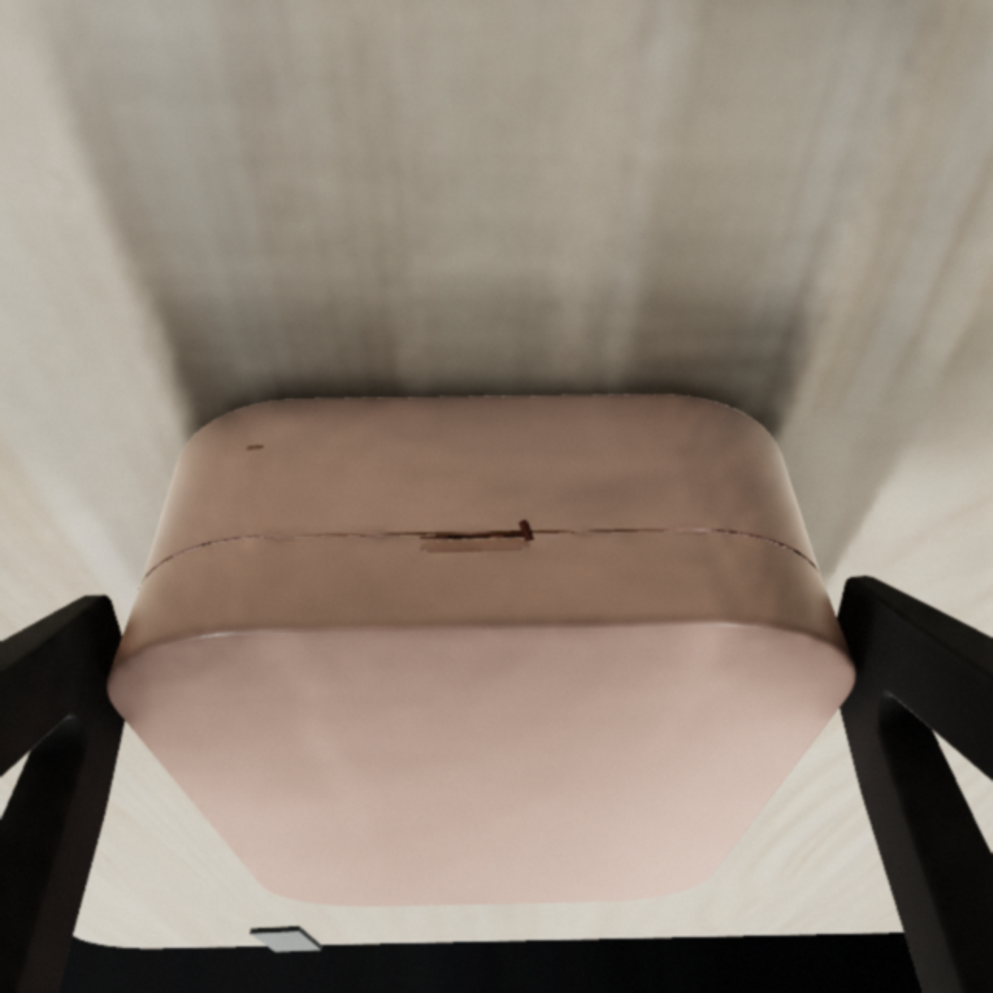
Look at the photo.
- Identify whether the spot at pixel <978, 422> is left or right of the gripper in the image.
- I'd say right.
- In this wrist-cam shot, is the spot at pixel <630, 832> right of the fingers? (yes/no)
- yes
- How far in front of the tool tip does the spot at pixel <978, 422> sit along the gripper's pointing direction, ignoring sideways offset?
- Around 1.7 cm forward.
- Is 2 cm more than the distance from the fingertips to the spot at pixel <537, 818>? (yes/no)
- no
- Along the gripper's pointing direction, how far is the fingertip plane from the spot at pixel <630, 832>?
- Something like 0.9 cm.
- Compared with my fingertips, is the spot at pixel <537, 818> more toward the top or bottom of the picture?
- The spot at pixel <537, 818> is closer to the bottom edge than the fingertips.
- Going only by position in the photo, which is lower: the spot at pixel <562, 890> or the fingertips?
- In the photo, the spot at pixel <562, 890> appears lower than the fingertips.
